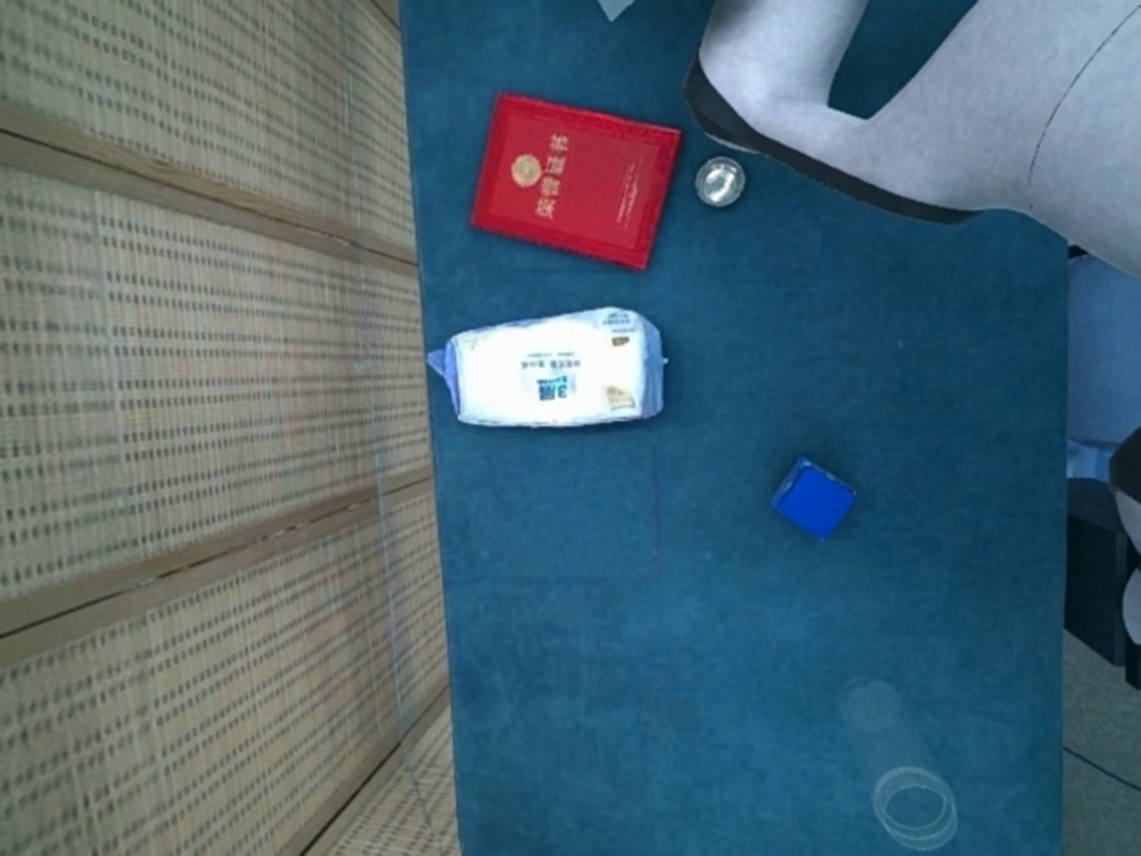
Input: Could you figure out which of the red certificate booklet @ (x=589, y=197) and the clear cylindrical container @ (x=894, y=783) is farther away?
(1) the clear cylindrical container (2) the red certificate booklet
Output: 2
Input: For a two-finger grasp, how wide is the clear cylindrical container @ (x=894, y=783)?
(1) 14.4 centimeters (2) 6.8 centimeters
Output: 2
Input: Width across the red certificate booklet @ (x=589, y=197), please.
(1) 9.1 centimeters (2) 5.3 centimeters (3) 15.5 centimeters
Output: 3
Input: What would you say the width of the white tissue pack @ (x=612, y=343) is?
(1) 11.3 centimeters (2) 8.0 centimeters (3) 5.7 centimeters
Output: 1
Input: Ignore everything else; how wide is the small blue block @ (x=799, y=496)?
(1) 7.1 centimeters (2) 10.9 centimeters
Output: 1
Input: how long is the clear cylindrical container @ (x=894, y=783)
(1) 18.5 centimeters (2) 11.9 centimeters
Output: 1
